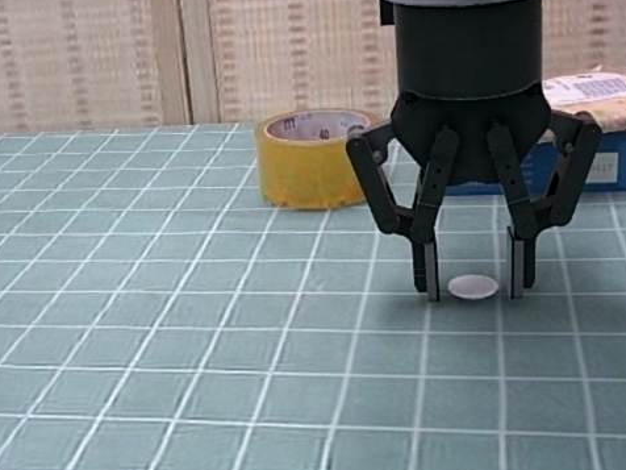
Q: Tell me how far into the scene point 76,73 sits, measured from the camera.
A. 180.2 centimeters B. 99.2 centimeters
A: B
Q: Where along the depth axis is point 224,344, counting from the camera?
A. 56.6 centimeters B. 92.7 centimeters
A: A
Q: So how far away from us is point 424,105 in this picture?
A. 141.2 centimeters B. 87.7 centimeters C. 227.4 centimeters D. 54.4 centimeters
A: D
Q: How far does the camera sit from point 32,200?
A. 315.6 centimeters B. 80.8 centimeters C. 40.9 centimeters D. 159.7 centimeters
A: B
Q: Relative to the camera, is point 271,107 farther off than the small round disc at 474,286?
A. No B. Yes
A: B
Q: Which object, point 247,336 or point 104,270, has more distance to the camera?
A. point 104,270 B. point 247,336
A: A
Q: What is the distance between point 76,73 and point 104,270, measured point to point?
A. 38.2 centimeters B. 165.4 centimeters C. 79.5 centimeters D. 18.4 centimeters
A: A
